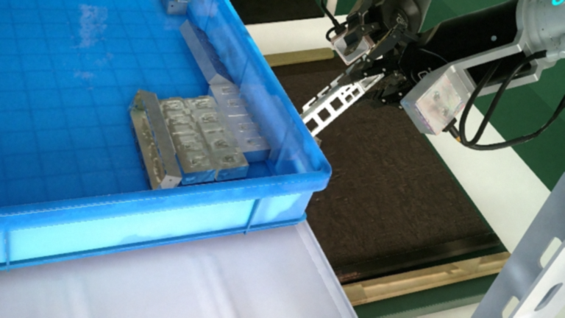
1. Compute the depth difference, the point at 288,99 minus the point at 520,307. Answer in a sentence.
The point at 288,99 is 35.4 cm farther back.
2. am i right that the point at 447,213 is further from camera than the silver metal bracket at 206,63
yes
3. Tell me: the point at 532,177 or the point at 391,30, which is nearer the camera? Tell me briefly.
The point at 391,30, by the look of it.
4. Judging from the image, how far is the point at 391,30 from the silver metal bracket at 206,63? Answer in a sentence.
My estimate is 21.4 cm.
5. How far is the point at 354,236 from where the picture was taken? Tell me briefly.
Roughly 96.5 cm from the viewpoint.
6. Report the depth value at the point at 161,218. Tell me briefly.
Maybe 52.5 cm.
